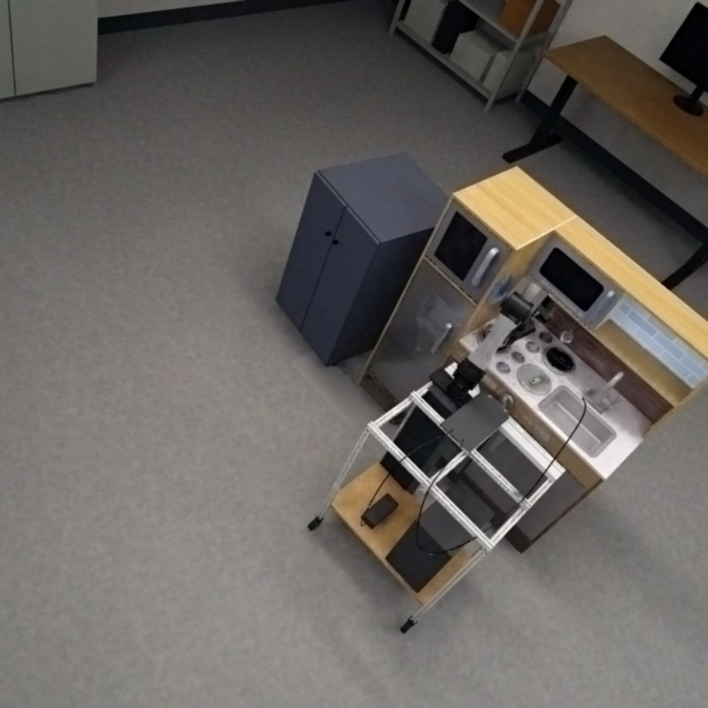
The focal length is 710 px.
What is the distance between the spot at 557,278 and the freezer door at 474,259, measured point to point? approx. 0.32 metres
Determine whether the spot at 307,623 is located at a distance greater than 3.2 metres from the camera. no
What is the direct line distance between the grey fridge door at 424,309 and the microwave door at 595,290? approx. 0.63 metres
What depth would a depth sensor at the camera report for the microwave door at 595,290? approx. 2.38 metres
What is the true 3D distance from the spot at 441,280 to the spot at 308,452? approx. 0.87 metres
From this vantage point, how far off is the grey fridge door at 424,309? approx. 2.69 metres
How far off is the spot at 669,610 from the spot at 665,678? approx. 0.29 metres
